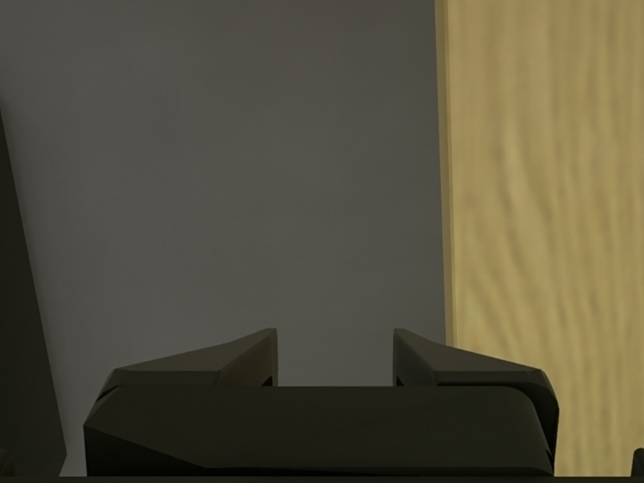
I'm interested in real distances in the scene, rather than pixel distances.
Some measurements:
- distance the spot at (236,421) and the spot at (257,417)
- 0.3 cm
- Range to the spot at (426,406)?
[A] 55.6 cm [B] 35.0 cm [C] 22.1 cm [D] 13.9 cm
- D
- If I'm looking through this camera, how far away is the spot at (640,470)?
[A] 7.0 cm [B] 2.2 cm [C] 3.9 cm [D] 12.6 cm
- D
